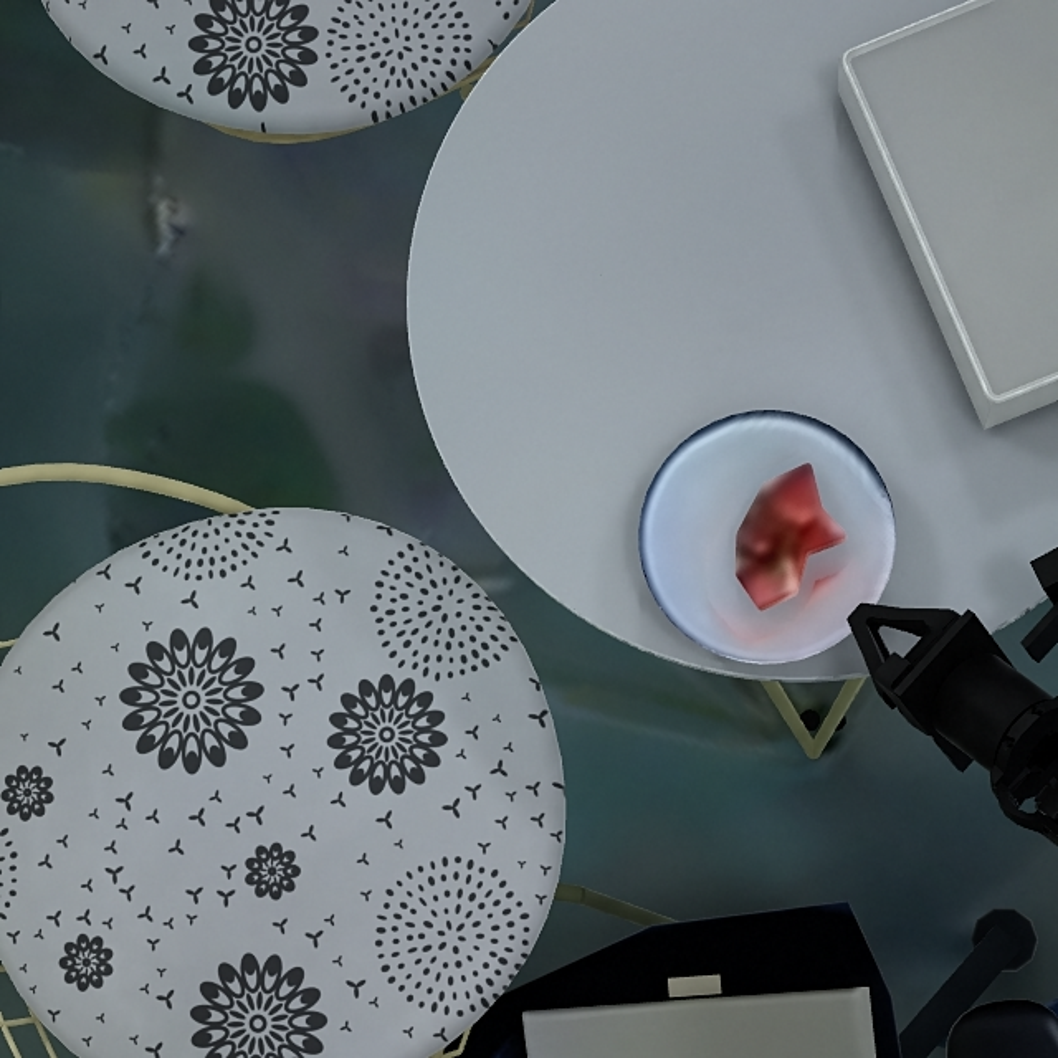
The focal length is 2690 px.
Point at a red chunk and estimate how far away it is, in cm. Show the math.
Pixel: (782, 536)
Opposite edges: (735, 561), (828, 514)
Size in the image = sqrt((828 - 735)^2 + (561 - 514)^2) = 104 px
True size ≈ 6.4 cm
Distance = focal length * true size / size in the image = 2690 * 6.4 / 104 = 165.5 cm
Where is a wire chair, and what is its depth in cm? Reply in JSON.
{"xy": [32, 473], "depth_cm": 186.8}
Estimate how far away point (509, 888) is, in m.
1.877
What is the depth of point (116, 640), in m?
1.933
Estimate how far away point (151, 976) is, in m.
1.890
